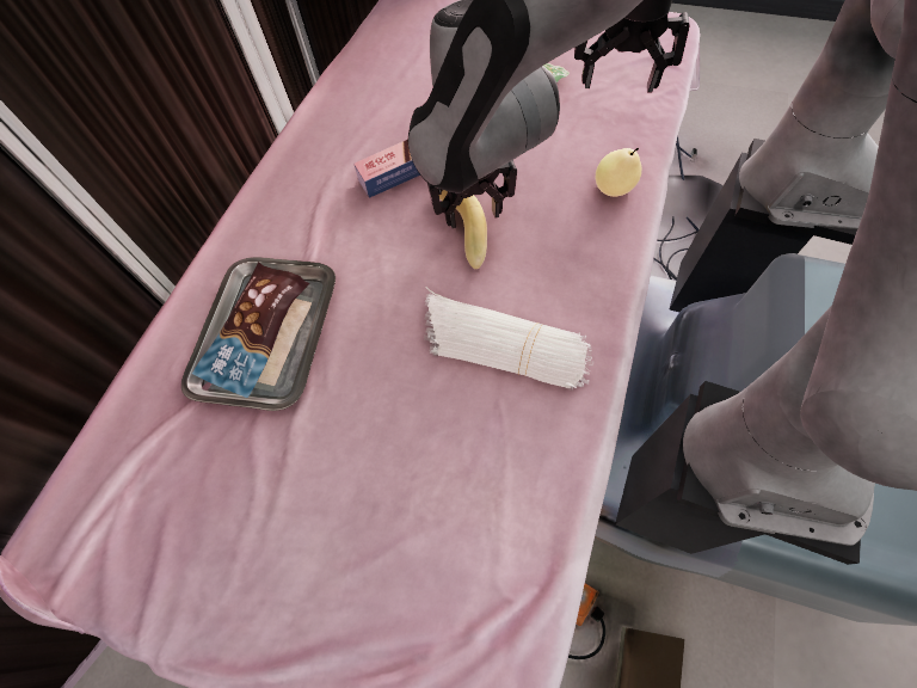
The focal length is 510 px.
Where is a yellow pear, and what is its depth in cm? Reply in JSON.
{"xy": [617, 179], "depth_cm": 83.9}
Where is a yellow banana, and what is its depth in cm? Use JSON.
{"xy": [474, 216], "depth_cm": 84.1}
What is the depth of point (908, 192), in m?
0.28
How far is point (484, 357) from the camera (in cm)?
72.1
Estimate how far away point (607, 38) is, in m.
0.72
